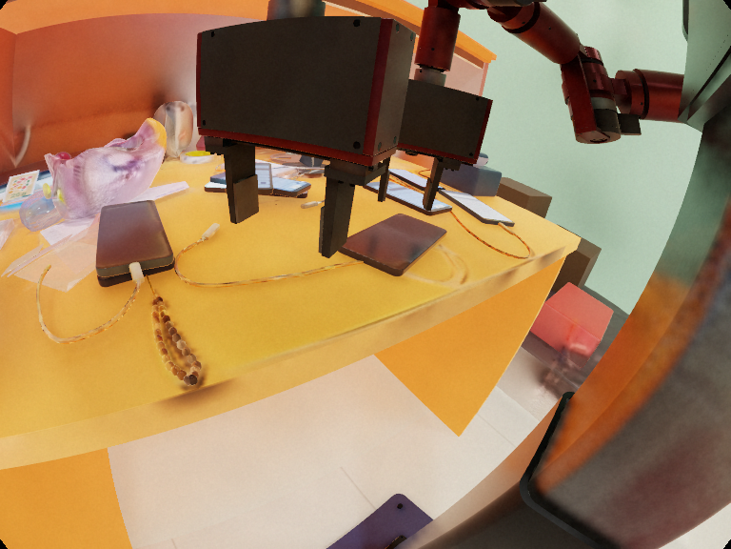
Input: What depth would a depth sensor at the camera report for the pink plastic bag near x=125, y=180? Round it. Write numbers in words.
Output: Thirty-two centimetres
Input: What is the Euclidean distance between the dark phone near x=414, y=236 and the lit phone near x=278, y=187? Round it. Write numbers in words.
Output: Twenty-two centimetres
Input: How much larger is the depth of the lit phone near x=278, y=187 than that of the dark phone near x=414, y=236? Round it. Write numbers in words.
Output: Six centimetres
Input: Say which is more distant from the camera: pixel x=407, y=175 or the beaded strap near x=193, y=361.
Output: Pixel x=407, y=175
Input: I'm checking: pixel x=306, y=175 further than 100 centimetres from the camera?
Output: No
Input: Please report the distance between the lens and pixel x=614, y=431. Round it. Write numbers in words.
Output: Thirteen centimetres
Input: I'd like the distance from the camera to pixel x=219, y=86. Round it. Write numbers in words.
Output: Seventeen centimetres
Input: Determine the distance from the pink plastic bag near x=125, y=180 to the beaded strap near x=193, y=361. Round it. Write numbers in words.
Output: Thirty-two centimetres
